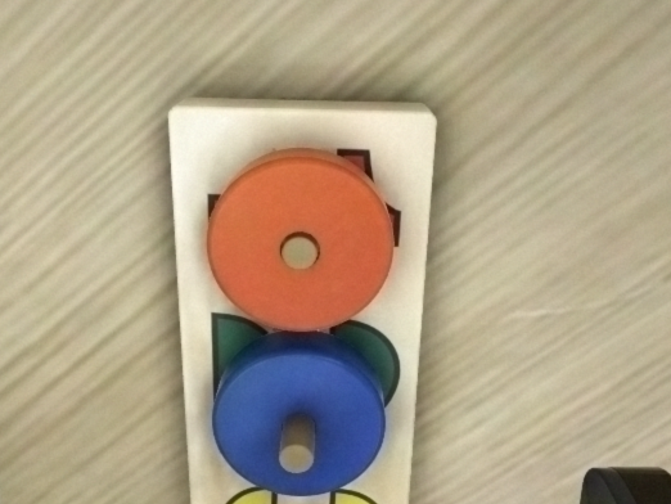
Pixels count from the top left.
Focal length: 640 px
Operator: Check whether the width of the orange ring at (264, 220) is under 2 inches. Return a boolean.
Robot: true
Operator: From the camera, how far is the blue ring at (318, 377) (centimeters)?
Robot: It's 13.3 centimeters away.
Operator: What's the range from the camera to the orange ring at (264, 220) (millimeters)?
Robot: 122 millimeters, roughly.
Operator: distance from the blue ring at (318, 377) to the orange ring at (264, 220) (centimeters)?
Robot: 3.6 centimeters or so.
